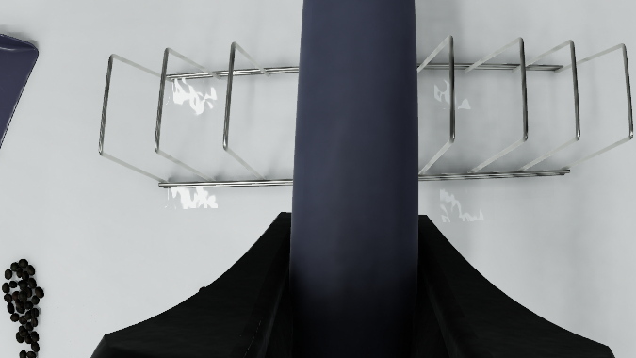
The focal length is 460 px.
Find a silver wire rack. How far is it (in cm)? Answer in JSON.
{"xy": [419, 67], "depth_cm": 31.6}
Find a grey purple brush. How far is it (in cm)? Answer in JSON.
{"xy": [345, 28], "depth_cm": 9.1}
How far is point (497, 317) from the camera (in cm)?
6.8
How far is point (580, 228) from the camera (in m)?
0.322
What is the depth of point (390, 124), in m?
0.089
